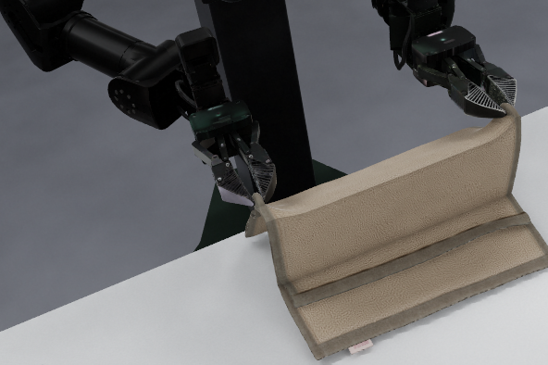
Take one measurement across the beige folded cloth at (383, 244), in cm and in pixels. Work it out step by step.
Physical span: about 33.3 cm
Edge pixels: (276, 283), (514, 197)
Span in the image = sqrt((514 - 276)^2 + (283 - 197)^2) = 253 px
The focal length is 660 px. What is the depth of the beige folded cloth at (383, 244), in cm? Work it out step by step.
Distance = focal length * physical span / span in the image = 660 * 33.3 / 253 = 86.9 cm
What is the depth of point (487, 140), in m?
0.797
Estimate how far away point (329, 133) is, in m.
2.442
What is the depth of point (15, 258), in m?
2.217
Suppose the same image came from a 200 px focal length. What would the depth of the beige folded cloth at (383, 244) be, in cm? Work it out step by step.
Distance = focal length * physical span / span in the image = 200 * 33.3 / 253 = 26.3 cm
